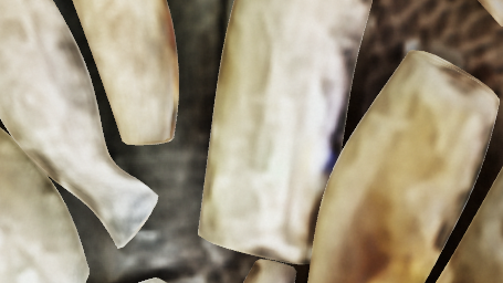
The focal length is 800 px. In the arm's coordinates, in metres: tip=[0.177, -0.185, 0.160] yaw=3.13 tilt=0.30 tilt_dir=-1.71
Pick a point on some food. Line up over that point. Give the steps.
Food: pixel (280, 75)
Spot straight below the gripper: (297, 91)
Offset right in the image: about -0.004 m
Offset up in the image: about 0.004 m
Image right, in the arm's axes = (cos(yaw), sin(yaw)) = (cos(3.13), sin(3.13)) = (-1.000, 0.012)
Image up, in the arm's axes = (-sin(yaw), cos(yaw)) = (-0.012, -1.000)
Move = offset right * image right + offset up * image up = -0.004 * (-1.000, 0.012) + 0.004 * (-0.012, -1.000) = (0.004, -0.004) m
Target = tip + move = (0.177, -0.185) + (0.004, -0.004) = (0.181, -0.189) m
Distance to move = sqrt(0.004^2 + (-0.004)^2) = 0.006 m
Lined up before moving (within 0.02 m)? 0.006 < 0.02, so yes
